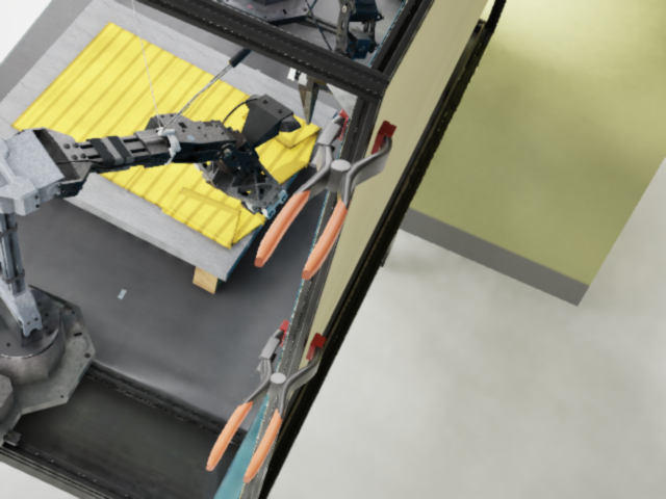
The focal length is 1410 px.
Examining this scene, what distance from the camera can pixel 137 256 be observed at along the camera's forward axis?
2295 millimetres

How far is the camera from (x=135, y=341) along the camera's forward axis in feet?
7.223

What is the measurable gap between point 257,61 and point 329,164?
4.597ft

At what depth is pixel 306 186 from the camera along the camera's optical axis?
120.0cm

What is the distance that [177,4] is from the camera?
1224 millimetres

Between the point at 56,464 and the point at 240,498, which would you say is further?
the point at 56,464

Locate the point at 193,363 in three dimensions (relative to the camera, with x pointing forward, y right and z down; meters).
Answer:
(2.197, -0.219, 0.178)

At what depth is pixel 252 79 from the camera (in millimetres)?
2429

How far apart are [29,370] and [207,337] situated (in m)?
0.304

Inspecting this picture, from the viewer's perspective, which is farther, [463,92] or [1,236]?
[463,92]

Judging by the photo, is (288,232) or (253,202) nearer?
(253,202)

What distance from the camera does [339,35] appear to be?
2.217 meters

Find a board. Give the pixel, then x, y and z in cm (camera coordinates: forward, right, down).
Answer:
(66,47), at (239.5, -45.5, -34.5)

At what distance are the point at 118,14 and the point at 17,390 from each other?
73.8 cm

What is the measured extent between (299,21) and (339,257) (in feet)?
3.123

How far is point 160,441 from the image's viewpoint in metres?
2.111

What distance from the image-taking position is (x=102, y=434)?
2101mm

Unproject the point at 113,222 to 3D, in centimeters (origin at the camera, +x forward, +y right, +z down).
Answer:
(222.2, -34.6, -4.2)
